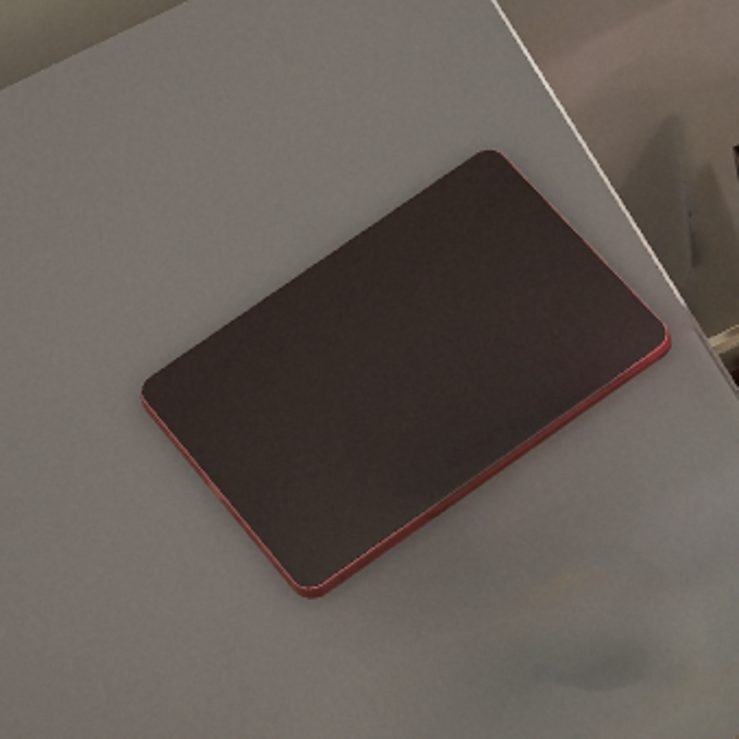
* **the dark rectangular slab seen at (469, 360) distance from lens:** 2.24 m.
* **the spot at (171, 493) distance from lens:** 2.25 m.
* **the spot at (229, 140) z distance from camera:** 2.37 m.
* **the spot at (633, 633) z distance from camera:** 2.14 m.
* **the spot at (679, 306) observed depth:** 2.25 m.
